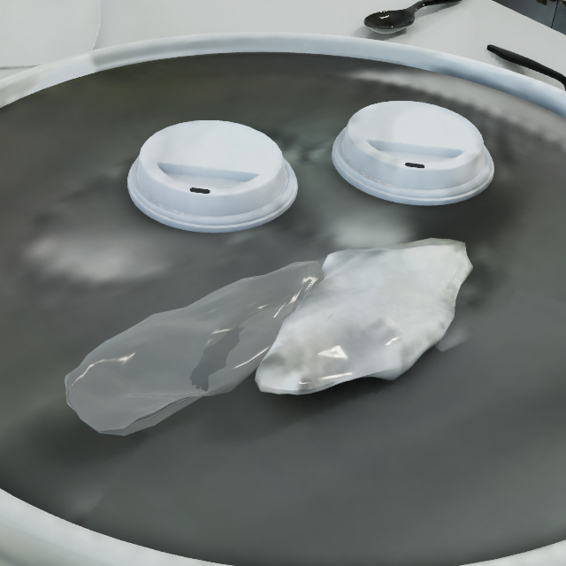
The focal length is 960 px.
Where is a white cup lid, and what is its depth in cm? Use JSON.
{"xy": [422, 165], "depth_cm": 50.4}
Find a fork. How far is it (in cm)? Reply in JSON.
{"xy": [523, 61], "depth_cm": 68.6}
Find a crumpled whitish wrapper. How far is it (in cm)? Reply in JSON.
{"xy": [361, 332], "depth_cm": 39.5}
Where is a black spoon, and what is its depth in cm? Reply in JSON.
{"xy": [401, 21], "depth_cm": 74.8}
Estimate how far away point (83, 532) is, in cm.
31.9
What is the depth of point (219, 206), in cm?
47.8
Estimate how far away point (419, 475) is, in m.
0.36
